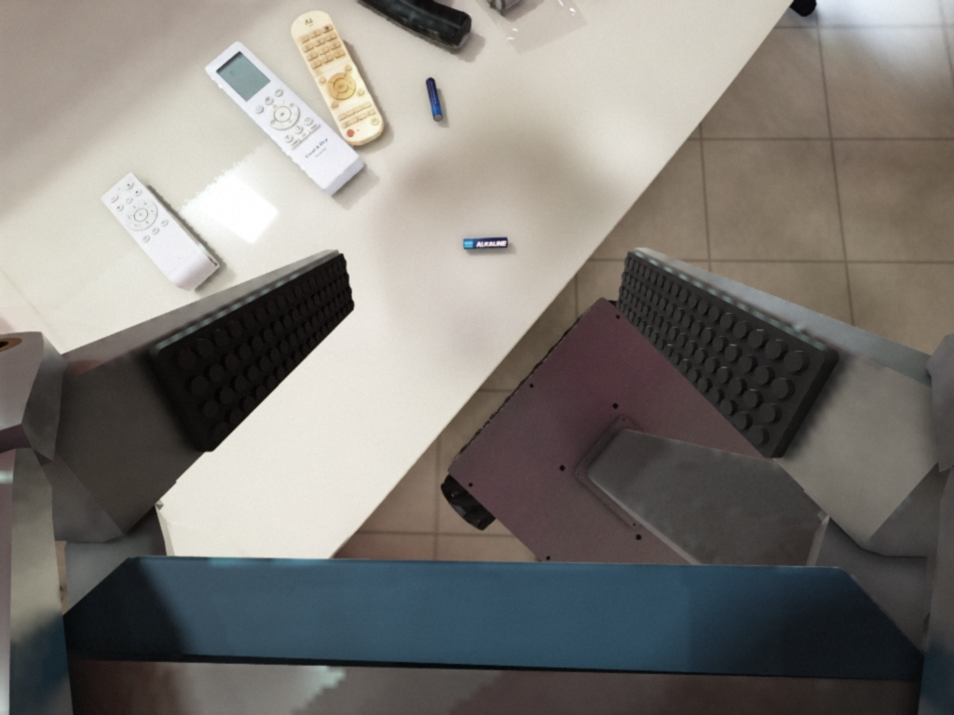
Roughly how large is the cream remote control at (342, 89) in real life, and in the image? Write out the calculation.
True span ≈ 14.9 cm
Edges: (305, 14), (369, 141)
Apparent span = sqrt((369 - 305)^2 + (141 - 14)^2) = 142 px
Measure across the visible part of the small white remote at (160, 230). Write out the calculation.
True span ≈ 4.2 cm
Edges: (142, 248), (176, 217)
Apparent span = sqrt((176 - 142)^2 + (248 - 217)^2) = 46 px
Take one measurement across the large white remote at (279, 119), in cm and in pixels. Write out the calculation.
True span ≈ 4.8 cm
Edges: (266, 133), (300, 100)
Apparent span = sqrt((300 - 266)^2 + (133 - 100)^2) = 47 px
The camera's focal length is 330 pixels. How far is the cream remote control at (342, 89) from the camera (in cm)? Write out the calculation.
Distance = focal length * true span / apparent span = 330 * 14.9 / 142 = 34.6 cm
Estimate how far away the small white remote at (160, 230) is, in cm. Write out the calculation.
Distance = focal length * true span / apparent span = 330 * 4.2 / 46 = 30.1 cm
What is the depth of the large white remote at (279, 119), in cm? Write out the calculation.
Distance = focal length * true span / apparent span = 330 * 4.8 / 47 = 33.7 cm
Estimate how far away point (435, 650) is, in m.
0.017
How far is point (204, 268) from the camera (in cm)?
31.8
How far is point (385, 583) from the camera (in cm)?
2.0
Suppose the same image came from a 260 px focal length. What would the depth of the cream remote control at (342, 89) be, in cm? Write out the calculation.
Distance = focal length * true span / apparent span = 260 * 14.9 / 142 = 27.3 cm
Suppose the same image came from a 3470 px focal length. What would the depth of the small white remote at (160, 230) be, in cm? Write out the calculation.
Distance = focal length * true span / apparent span = 3470 * 4.2 / 46 = 316.8 cm
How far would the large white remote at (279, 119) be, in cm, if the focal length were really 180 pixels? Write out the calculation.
Distance = focal length * true span / apparent span = 180 * 4.8 / 47 = 18.4 cm
